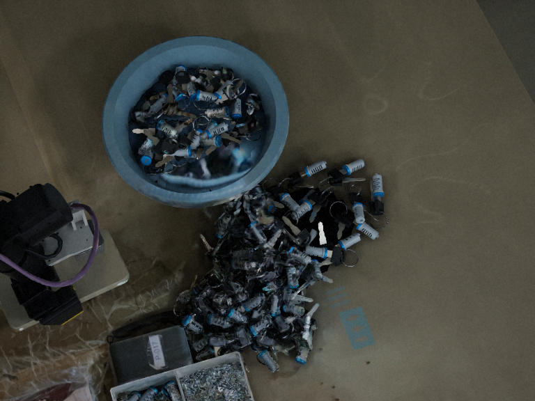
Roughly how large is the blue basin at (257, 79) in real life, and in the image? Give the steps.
Physical span ≈ 26.0 cm
Edge pixels: (101, 121), (289, 121)
Apparent span = 289 - 101 = 188 px
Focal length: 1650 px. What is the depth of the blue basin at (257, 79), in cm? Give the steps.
Distance from the camera = focal length × physical span / apparent span = 1650 × 26.0 / 188 = 228.2 cm
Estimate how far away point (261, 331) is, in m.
2.209
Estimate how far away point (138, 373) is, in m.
2.200
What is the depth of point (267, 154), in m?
2.254
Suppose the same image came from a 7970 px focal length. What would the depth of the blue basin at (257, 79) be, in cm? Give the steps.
Distance from the camera = focal length × physical span / apparent span = 7970 × 26.0 / 188 = 1102.2 cm
